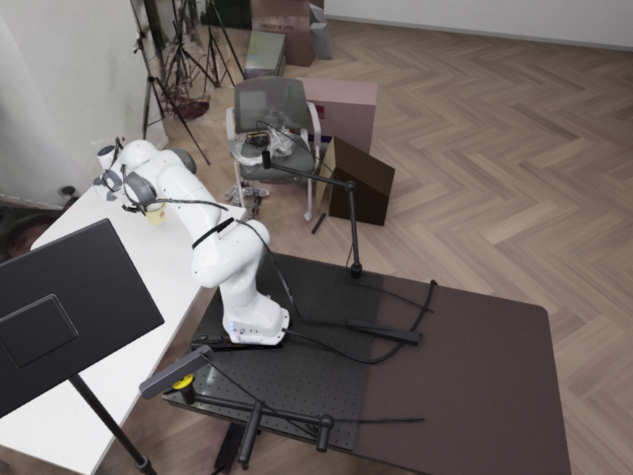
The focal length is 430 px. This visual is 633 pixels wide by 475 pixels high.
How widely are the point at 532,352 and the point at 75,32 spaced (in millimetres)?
2855

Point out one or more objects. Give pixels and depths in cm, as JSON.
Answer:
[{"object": "gray chair", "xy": [289, 105], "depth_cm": 288.2}]

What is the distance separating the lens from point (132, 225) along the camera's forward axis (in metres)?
1.938

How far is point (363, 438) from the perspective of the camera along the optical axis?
1.261 meters

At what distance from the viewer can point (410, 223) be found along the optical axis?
304.9 cm

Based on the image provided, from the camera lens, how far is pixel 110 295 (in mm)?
724

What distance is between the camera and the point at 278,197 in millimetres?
3216

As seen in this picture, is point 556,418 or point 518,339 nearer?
point 556,418

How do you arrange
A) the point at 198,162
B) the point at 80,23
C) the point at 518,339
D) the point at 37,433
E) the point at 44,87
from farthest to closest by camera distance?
the point at 198,162, the point at 80,23, the point at 44,87, the point at 518,339, the point at 37,433

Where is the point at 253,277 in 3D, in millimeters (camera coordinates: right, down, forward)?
(-188, 120, 1282)

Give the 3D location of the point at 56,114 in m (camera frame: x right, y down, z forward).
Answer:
(-1.510, -0.713, 2.479)

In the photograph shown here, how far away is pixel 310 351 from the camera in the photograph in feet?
4.727

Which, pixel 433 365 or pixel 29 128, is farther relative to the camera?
pixel 29 128

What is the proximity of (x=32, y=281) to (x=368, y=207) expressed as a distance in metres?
2.399

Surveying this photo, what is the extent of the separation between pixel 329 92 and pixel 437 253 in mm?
1341

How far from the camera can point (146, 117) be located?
315.8 centimetres

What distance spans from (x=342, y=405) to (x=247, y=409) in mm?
395

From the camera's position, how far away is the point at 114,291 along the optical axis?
28.64 inches
